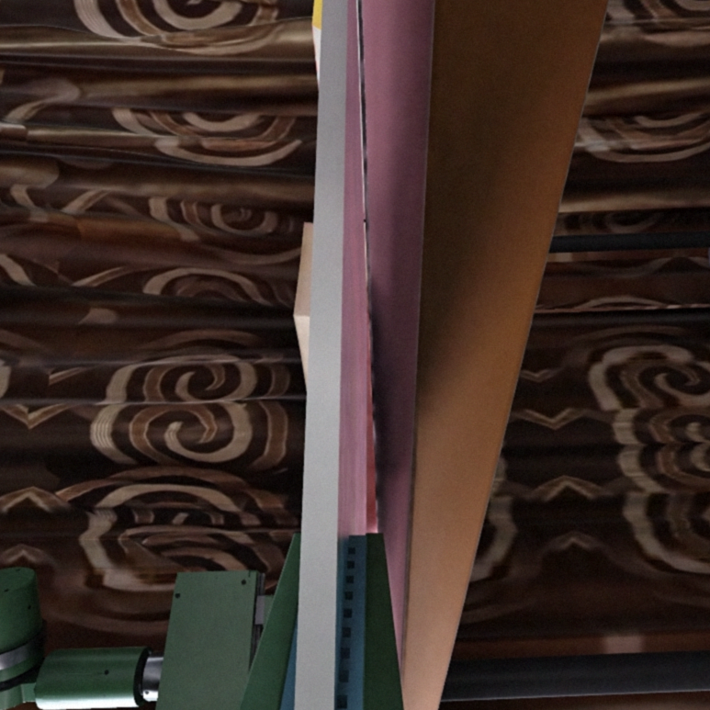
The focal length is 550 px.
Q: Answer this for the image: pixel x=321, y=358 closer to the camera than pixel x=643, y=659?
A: yes
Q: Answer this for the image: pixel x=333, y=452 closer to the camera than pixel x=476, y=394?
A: yes
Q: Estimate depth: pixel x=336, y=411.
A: 8.0 centimetres
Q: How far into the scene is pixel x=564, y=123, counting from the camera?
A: 7.5 centimetres
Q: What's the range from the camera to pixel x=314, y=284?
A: 8.7 centimetres
